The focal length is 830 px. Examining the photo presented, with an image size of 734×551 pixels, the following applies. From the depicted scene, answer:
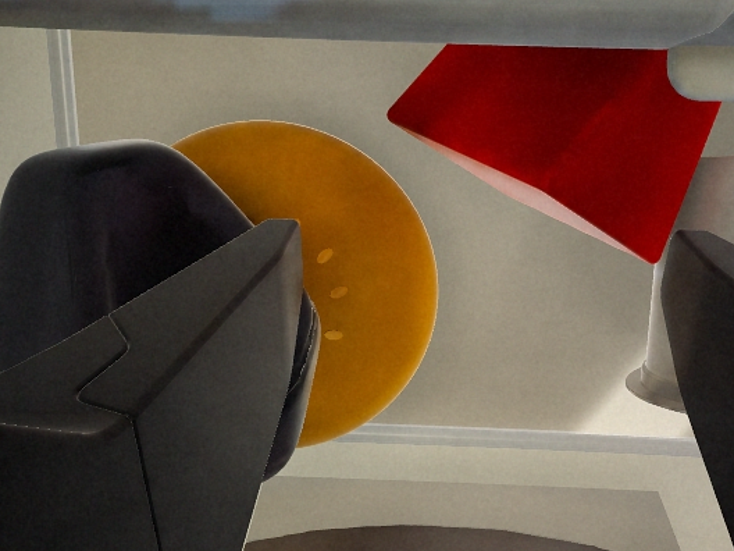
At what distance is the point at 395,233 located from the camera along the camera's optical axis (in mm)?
167

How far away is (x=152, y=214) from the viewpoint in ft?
0.414

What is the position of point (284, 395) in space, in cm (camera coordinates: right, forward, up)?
(-1.0, 10.1, -1.5)

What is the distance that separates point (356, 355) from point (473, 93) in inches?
2.29

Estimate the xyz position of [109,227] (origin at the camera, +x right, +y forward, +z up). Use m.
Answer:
(-0.037, 0.123, 0.007)

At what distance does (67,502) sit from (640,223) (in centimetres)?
11.2

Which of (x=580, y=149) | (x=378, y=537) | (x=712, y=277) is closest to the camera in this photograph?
(x=712, y=277)

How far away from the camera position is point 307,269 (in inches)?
6.37

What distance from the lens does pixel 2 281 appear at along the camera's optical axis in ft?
0.451

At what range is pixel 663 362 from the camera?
0.508ft

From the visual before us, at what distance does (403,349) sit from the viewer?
173 millimetres

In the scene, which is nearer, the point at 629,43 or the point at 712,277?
the point at 629,43

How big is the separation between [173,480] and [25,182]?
0.271 feet

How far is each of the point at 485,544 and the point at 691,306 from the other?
3.40 inches

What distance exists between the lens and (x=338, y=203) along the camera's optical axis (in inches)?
6.40

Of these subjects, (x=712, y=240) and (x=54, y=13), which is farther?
(x=712, y=240)

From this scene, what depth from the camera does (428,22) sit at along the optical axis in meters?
0.046

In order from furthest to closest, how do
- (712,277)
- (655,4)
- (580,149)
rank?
1. (580,149)
2. (712,277)
3. (655,4)

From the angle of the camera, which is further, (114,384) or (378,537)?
(378,537)

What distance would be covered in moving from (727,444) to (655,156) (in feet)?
0.200

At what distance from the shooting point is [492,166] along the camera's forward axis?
130 millimetres

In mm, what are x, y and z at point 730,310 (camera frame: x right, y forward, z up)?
(39, 87, -4)

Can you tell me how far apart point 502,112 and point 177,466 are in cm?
8.5
